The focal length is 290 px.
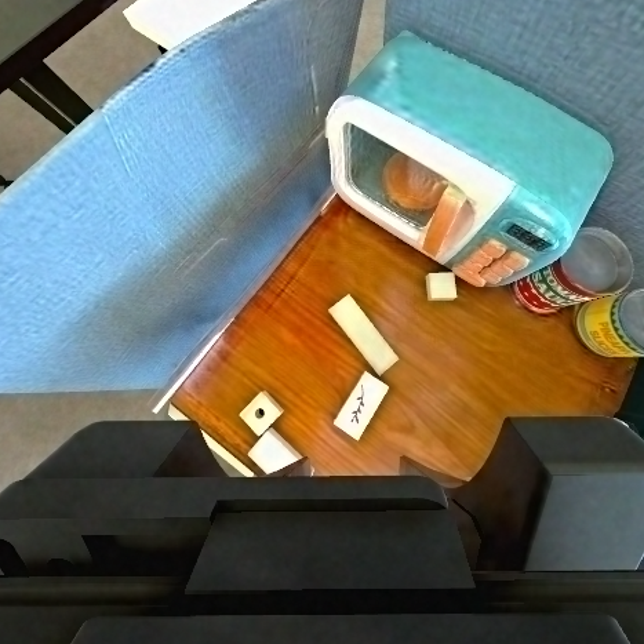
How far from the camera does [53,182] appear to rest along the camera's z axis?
0.276 m

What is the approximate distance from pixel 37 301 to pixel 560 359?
22.20 inches

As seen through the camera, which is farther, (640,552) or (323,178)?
(323,178)

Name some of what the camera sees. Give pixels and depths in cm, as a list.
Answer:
- teal toy microwave (479, 137): 17.9 cm
- long wooden block (370, 338): 31.5 cm
- small block (262, 401): 31.5 cm

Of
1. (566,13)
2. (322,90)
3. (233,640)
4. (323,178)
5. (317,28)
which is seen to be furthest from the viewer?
(323,178)

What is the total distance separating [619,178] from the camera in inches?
8.05

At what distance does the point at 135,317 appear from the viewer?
0.443m

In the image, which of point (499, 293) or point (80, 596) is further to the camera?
point (499, 293)

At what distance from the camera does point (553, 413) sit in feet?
0.966

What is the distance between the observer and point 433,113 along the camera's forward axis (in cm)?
18.5

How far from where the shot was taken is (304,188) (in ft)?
1.745

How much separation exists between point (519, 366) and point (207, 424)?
343 mm

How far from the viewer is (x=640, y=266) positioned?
26.2 centimetres

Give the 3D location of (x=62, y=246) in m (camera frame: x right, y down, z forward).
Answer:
(-0.254, -0.084, 0.315)

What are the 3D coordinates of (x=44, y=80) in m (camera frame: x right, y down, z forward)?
(-0.431, -0.393, 0.468)

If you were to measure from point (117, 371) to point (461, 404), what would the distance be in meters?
0.490

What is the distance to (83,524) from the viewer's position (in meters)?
0.041

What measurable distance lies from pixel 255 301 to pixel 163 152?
0.634 feet
